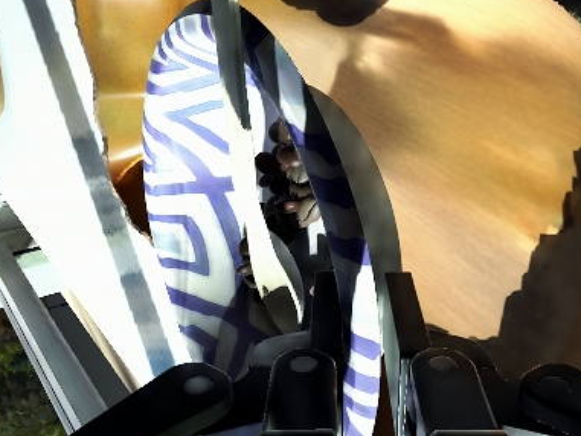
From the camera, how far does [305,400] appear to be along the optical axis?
0.331 ft

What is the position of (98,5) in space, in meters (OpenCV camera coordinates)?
(-0.141, -0.157, 0.449)

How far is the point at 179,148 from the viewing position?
23.4 centimetres

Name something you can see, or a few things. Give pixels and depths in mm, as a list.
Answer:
- spoon (232, 72): 148 mm

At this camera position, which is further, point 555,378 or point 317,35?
point 317,35

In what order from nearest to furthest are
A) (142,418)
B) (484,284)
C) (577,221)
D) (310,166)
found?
(142,418), (310,166), (577,221), (484,284)

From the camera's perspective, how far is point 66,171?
90.4cm

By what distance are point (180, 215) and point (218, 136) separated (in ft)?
0.124

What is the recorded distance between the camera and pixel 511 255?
247mm

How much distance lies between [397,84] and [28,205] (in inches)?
42.66

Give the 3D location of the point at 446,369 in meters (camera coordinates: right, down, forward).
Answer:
(0.028, 0.027, 0.107)

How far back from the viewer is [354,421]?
0.141 metres

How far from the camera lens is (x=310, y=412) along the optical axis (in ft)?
0.321

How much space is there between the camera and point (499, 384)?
4.39 inches

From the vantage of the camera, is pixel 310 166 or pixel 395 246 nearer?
pixel 310 166

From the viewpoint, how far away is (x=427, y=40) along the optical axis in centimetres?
25.8

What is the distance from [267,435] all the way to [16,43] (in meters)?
1.049

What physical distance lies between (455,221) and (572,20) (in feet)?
0.384
